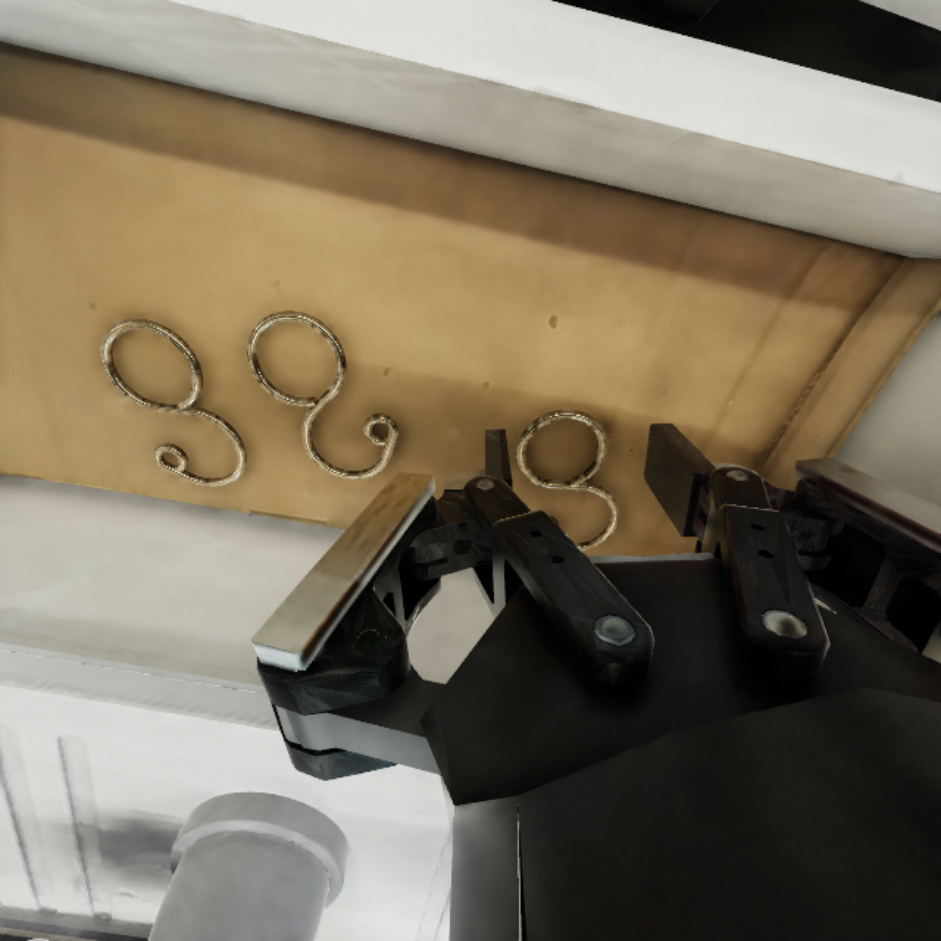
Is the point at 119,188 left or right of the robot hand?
Left

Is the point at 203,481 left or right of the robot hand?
Left

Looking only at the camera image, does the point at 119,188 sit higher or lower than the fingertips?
Higher

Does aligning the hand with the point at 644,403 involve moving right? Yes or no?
Yes

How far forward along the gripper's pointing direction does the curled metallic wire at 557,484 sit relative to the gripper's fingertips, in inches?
0.8 in

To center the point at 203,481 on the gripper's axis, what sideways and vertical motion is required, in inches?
Left: 5.9 in, then down: 1.0 in

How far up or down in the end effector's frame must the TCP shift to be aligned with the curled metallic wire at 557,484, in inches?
Down: 1.0 in

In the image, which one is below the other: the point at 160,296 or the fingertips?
The fingertips

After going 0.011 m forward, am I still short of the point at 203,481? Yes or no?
Yes

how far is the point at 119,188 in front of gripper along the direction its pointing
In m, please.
0.017 m

